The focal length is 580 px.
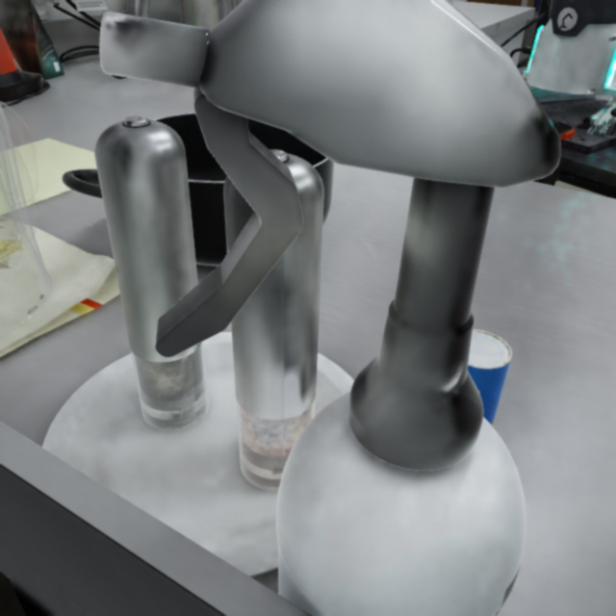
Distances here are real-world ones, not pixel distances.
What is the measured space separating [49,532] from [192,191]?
352mm

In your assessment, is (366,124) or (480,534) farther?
(480,534)

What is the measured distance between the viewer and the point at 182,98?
1.202 meters

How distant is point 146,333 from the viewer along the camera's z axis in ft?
1.228

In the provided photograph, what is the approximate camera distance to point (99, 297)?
1.864 feet

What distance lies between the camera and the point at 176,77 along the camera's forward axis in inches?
5.18

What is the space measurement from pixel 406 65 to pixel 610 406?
41.6cm

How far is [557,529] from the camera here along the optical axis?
365 mm

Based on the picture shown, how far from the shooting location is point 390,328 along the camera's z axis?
18.6 cm

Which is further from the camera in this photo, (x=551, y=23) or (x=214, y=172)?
(x=551, y=23)

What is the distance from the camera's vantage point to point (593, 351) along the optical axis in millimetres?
518

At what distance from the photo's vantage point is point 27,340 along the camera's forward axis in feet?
1.659

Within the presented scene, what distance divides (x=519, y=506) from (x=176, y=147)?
24.7 centimetres

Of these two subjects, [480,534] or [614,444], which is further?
[614,444]

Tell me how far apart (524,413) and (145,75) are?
0.402 meters

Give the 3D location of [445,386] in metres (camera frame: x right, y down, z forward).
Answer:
(0.044, 0.025, 0.186)

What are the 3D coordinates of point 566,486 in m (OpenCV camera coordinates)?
(0.174, 0.120, 0.393)
